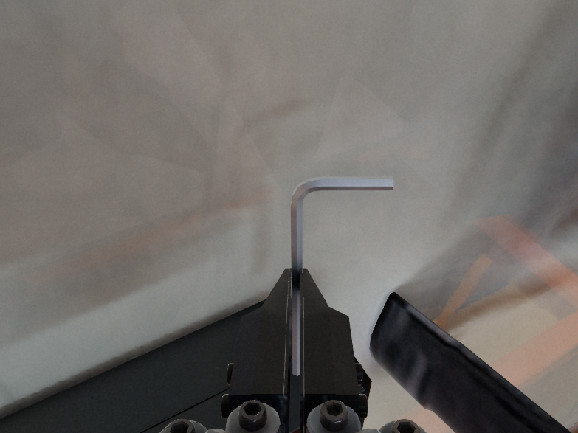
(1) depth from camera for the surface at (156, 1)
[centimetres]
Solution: 12.5
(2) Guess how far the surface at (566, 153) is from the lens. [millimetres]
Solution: 275
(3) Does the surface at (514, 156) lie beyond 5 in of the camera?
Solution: yes
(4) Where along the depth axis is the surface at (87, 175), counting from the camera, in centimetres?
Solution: 14.4
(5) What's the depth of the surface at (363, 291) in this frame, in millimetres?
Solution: 255
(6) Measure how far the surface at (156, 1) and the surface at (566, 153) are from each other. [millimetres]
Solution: 236
